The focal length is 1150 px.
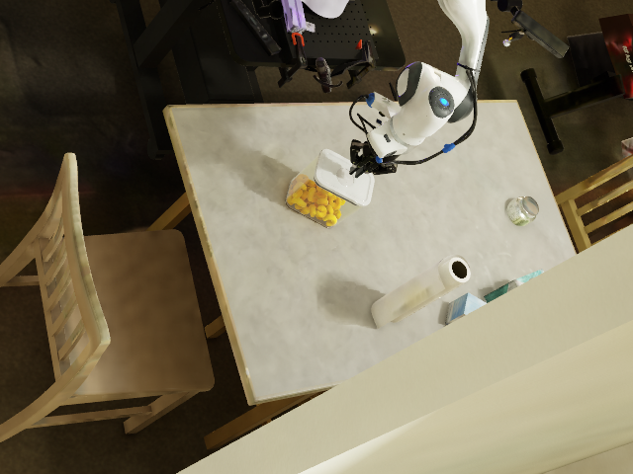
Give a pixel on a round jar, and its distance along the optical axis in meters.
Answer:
(511, 211), 3.253 meters

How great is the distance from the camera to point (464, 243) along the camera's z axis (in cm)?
313.7

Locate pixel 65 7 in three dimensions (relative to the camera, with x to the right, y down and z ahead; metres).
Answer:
(-0.805, -0.738, 3.694)

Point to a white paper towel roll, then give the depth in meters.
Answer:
[398,309], 2.786 meters

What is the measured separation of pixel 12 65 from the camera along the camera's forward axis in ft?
11.487

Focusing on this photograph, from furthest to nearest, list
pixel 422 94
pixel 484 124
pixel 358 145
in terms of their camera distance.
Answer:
pixel 484 124 → pixel 358 145 → pixel 422 94

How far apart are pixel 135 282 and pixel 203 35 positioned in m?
1.046

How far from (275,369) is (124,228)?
101.8cm

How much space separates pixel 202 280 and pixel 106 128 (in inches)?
22.18

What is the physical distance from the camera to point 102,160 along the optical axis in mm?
3537

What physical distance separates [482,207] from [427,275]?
603mm

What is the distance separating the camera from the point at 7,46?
3.519 meters

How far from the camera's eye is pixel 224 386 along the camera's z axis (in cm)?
344.6

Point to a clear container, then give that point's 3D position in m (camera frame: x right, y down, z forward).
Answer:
(328, 207), at (0.030, -0.071, 2.818)

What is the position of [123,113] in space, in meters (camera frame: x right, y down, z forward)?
(-0.613, -0.393, 3.648)

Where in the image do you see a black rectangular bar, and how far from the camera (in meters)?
(253, 27), 3.067 meters

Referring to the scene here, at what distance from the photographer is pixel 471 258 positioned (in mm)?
3129

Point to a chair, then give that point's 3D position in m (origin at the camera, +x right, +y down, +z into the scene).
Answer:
(101, 341), at (-0.430, 0.209, 2.301)

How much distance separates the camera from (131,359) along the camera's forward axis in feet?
9.220

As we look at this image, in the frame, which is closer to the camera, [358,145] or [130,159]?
[358,145]

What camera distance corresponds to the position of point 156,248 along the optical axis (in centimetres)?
297.6

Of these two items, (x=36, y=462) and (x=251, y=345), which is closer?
(x=251, y=345)
